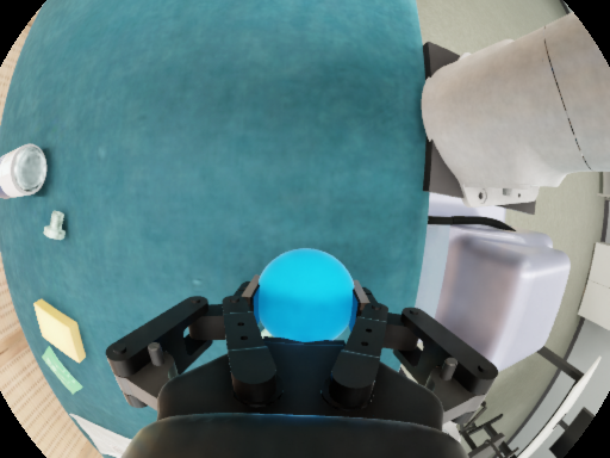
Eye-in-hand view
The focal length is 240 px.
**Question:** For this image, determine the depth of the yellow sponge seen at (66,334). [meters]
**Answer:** Around 0.19 m.

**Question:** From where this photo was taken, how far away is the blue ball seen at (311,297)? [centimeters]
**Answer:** It's about 12 cm away.

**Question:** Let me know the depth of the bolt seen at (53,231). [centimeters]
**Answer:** The camera is 16 cm from the bolt seen at (53,231).

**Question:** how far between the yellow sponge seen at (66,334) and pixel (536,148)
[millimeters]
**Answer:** 540 mm

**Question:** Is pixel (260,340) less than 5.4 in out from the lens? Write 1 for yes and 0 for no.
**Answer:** 1

